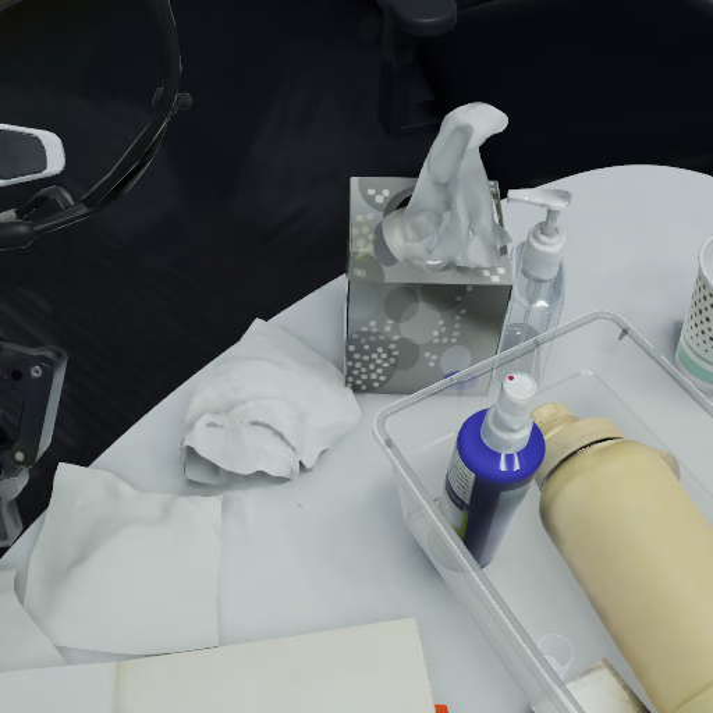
Input: Give me the range from the camera to the crumpled white tissue located at x=304, y=414.
Output: approximately 0.70 meters
Input: At what distance from the camera does the spot at pixel x=167, y=263 appear?
Output: approximately 1.85 meters
Input: What is the direct line distance between the crumpled white tissue located at x=304, y=414 and the spot at pixel x=392, y=132?
Output: approximately 0.83 meters
Input: the depth at the spot at pixel x=61, y=432?
Output: approximately 1.59 meters
Input: Is it the spot at pixel x=670, y=103 or the spot at pixel x=382, y=390 that's closer to the camera?
Output: the spot at pixel x=382, y=390
Input: Taking 0.3 meters as the threshold, is the spot at pixel x=288, y=529 beyond it from the camera?
Output: yep
